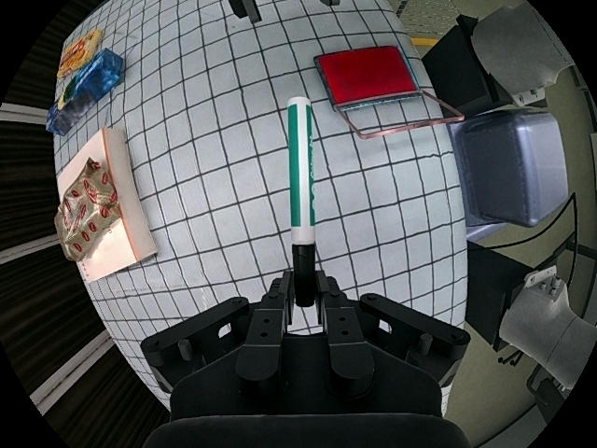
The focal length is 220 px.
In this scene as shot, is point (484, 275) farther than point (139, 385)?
No

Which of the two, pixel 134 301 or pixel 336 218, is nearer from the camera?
pixel 336 218

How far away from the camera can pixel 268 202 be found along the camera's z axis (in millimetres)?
259

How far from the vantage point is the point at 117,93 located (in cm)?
23.1

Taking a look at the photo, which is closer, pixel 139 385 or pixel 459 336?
pixel 459 336

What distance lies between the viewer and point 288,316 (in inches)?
4.66

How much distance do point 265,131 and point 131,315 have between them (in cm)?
39.3

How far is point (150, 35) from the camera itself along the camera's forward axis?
0.705 ft

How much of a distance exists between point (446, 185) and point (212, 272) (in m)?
0.34

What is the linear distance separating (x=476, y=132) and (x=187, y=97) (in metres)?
0.51

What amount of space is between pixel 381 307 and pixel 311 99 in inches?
9.38

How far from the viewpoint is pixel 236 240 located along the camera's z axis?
0.27m

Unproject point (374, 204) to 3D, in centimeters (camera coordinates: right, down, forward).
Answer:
(9.2, -2.3, 25.6)

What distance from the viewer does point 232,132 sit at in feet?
0.81

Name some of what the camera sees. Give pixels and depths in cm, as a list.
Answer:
- green marker (303, 209): 13.9 cm
- blue box (92, 87): 19.6 cm
- foil bag (82, 223): 19.2 cm
- black marker cap (308, 252): 14.0 cm

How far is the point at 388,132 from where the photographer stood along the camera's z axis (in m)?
0.17

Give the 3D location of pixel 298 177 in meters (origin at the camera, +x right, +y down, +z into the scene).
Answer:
(0.000, -0.029, 0.138)

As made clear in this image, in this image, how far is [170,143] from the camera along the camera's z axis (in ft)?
0.81
